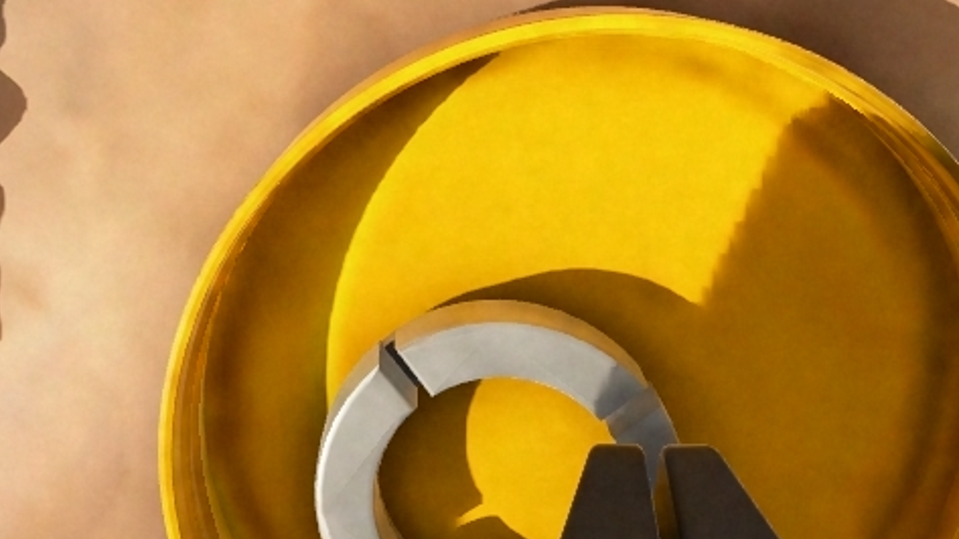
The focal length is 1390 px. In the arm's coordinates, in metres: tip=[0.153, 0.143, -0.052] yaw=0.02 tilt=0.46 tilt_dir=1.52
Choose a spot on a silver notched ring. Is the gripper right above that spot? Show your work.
Silver notched ring: at (582, 373)
Spot straight below the gripper: (591, 345)
Offset right in the picture ≈ -0.001 m
Offset up in the picture ≈ -0.003 m
Picture right, in the arm's axes = (cos(yaw), sin(yaw)) = (cos(0.02), sin(0.02)) = (1.000, 0.020)
Picture up, in the arm's axes = (-sin(yaw), cos(yaw)) = (-0.020, 1.000)
Move = offset right * picture right + offset up * picture up = -0.001 * (1.000, 0.020) + (-0.003) * (-0.020, 1.000) = (-0.001, -0.003) m
New position = tip + move = (0.153, 0.143) + (-0.001, -0.003) = (0.152, 0.140) m
Distance to move = sqrt((-0.001)^2 + (-0.003)^2) = 0.003 m
Lined up (within 0.02 m)? 0.003 < 0.02, so yes
